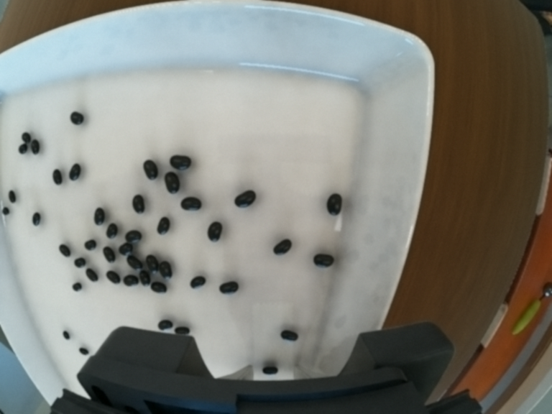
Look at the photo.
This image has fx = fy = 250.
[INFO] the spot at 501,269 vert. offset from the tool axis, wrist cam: 5 cm up
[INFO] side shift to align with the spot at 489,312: 18 cm to the right
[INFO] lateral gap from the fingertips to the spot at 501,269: 17 cm to the right
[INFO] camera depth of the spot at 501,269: 13 cm
